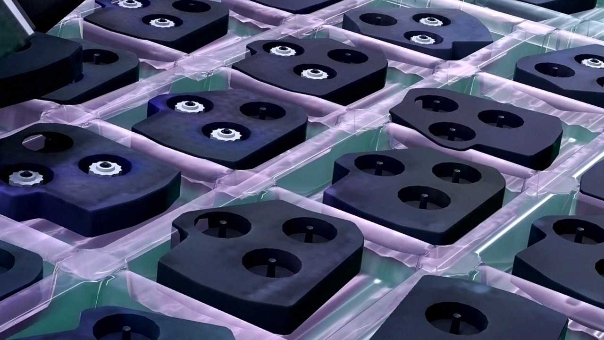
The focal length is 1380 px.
Q: Is pixel (329, 67) less than 30 centimetres from the camera? (yes/no)
A: no
Q: Tell me how far it is between pixel (477, 97) and pixel (248, 219).
A: distance from pixel (477, 97) to pixel (248, 219) is roughly 11.3 centimetres
Q: Quick one: depth of pixel (415, 23)?
A: Relative to the camera, pixel (415, 23) sits at a depth of 46.6 centimetres.
